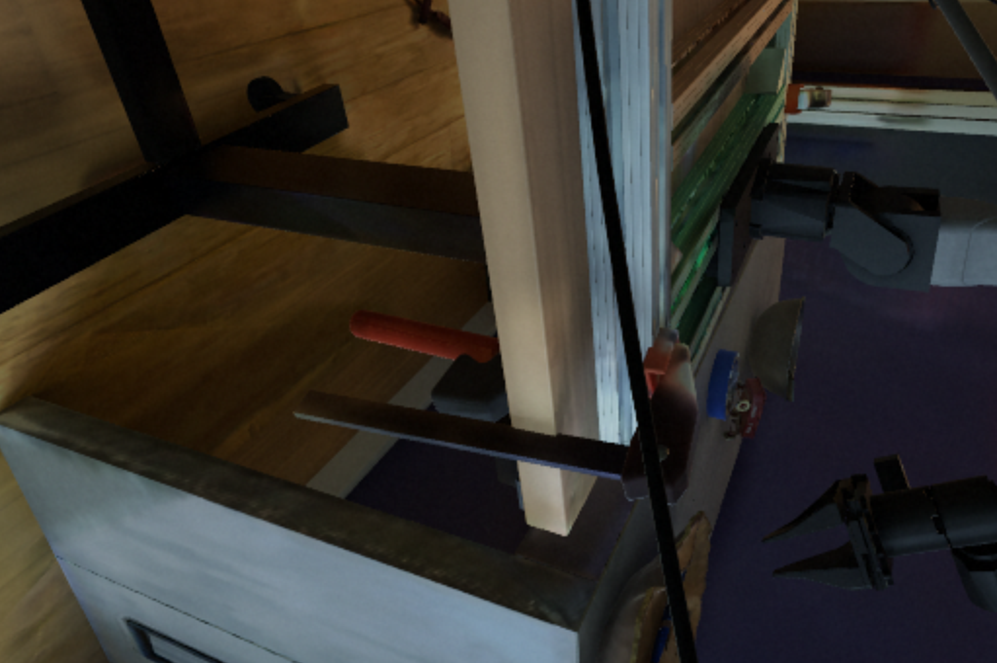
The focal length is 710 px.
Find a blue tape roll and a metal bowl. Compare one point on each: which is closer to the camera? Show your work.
Blue tape roll: pixel (724, 390), depth ~ 93.5 cm
Metal bowl: pixel (783, 342), depth ~ 122.7 cm
Compare the depths: 93.5 < 122.7
Closer to the camera: blue tape roll
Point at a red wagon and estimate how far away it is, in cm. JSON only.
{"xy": [748, 410], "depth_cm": 109.8}
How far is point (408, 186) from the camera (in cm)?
74.7
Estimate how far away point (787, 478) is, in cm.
134.1
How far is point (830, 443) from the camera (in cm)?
141.6
